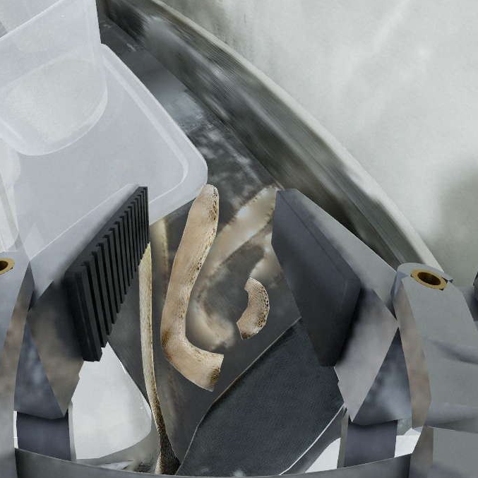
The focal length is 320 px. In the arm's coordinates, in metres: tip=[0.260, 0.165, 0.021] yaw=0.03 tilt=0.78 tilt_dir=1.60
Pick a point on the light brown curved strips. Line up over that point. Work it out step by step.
Light brown curved strips: at (198, 227)
Where the gripper would land: (208, 260)
Offset right in the picture ≈ -0.006 m
Offset up in the picture ≈ 0.011 m
Picture right, in the arm's axes = (cos(yaw), sin(yaw)) = (cos(0.03), sin(0.03)) = (1.000, 0.030)
Picture up, in the arm's axes = (-sin(yaw), cos(yaw)) = (-0.030, 1.000)
Move = offset right * picture right + offset up * picture up = -0.006 * (1.000, 0.030) + 0.011 * (-0.030, 1.000) = (-0.006, 0.011) m
Target = tip + move = (0.260, 0.165) + (-0.006, 0.011) = (0.254, 0.176) m
Length of the move = sqrt((-0.006)^2 + 0.011^2) = 0.013 m
Lined up before the move (within 0.02 m)? 0.013 < 0.02, so yes
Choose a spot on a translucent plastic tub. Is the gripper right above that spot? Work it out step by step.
Translucent plastic tub: at (27, 39)
Where the gripper would land: (208, 260)
Offset right in the picture ≈ -0.079 m
Offset up in the picture ≈ 0.064 m
Picture right, in the arm's axes = (cos(yaw), sin(yaw)) = (cos(0.03), sin(0.03)) = (1.000, 0.030)
Picture up, in the arm's axes = (-sin(yaw), cos(yaw)) = (-0.030, 1.000)
Move = offset right * picture right + offset up * picture up = -0.079 * (1.000, 0.030) + 0.064 * (-0.030, 1.000) = (-0.081, 0.062) m
Target = tip + move = (0.260, 0.165) + (-0.081, 0.062) = (0.179, 0.227) m
Length of the move = sqrt((-0.081)^2 + 0.062^2) = 0.102 m
Lined up (within 0.02 m)? 0.102 >= 0.02, so no
